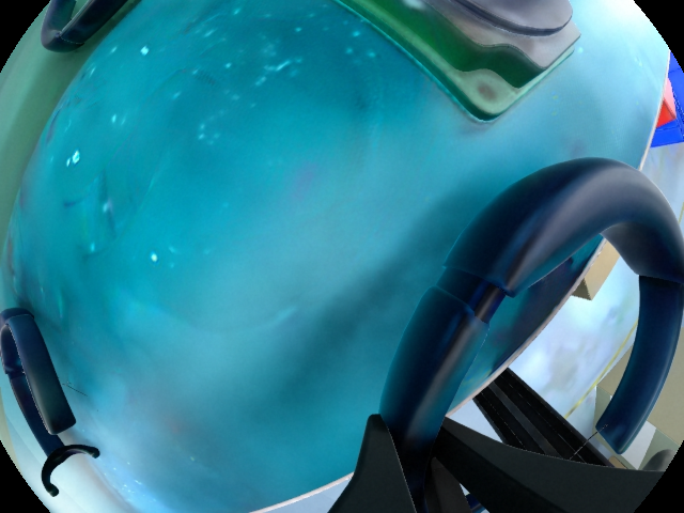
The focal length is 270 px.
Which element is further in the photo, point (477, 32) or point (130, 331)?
point (130, 331)

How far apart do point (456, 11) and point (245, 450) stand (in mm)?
250

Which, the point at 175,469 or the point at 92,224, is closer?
the point at 92,224

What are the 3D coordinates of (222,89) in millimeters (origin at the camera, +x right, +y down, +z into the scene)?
(-58, -81, 103)

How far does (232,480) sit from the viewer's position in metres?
0.131

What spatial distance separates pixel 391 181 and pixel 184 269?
0.342 ft

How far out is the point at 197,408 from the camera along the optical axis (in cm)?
12.3

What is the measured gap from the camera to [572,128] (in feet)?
0.342

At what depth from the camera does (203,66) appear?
0.101 m

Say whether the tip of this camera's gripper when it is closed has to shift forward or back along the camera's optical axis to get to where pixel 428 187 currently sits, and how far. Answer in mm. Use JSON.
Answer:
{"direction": "forward", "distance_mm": 44}

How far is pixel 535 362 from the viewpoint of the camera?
91.3 centimetres

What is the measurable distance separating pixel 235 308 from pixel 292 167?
68 millimetres

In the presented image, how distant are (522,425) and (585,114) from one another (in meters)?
0.453

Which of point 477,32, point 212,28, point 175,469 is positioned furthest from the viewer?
point 175,469

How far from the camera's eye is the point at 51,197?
0.107 meters

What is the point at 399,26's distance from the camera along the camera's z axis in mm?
91

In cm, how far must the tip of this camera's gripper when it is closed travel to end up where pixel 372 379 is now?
5.5

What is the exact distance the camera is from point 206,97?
0.104m

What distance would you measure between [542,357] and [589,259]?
118.9cm

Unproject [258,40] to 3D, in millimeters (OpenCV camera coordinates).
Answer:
(-43, -110, 100)

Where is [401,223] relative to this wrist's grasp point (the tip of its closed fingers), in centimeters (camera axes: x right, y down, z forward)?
(0.9, -6.4, 4.5)

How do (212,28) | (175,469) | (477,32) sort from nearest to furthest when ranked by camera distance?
(477,32), (212,28), (175,469)

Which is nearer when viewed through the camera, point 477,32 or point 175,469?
point 477,32

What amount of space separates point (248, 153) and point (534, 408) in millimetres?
504

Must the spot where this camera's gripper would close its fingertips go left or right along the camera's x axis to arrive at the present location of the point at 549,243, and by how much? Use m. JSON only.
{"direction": "right", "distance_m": 0.021}

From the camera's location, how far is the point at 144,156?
4.20 inches

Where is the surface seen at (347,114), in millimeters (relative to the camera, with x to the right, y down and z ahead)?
(3, -62, 106)
